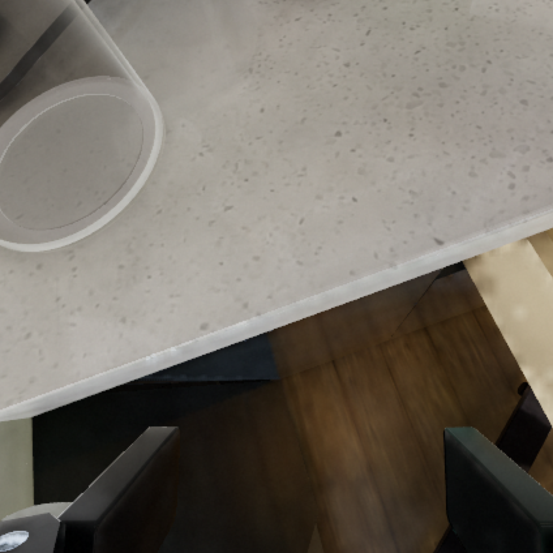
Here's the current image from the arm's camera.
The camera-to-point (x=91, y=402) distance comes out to 0.28m.
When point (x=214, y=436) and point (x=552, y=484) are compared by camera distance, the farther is point (x=552, y=484).
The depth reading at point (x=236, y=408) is 0.56m.
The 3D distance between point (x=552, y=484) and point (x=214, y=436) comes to 0.87m.
